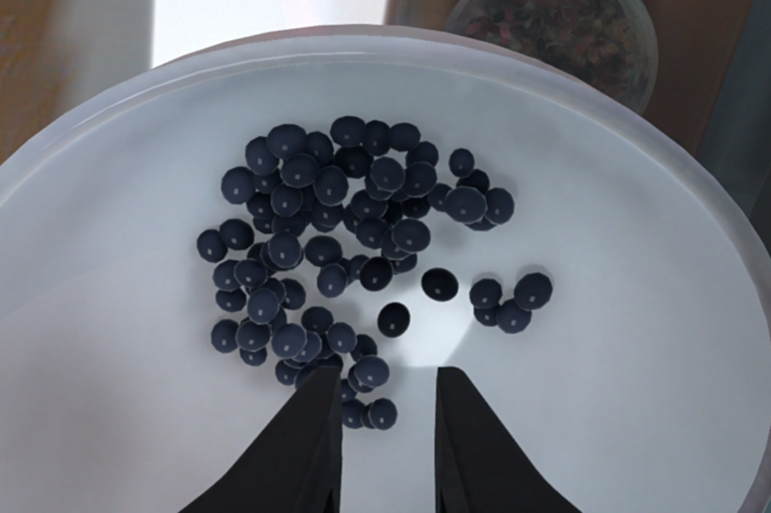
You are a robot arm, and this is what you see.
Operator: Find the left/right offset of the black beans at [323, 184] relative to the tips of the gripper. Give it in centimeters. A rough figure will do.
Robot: Left by 1cm.
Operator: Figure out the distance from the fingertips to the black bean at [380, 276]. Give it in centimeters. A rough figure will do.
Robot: 4cm.
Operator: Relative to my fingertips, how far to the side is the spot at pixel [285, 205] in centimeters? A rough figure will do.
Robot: Left by 2cm.
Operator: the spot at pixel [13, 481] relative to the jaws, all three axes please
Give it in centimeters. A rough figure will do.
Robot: Left by 6cm, down by 3cm and forward by 1cm.
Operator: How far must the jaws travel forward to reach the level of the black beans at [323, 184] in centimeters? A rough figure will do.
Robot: 4cm.
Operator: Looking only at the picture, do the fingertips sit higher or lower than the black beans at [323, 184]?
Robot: Lower.
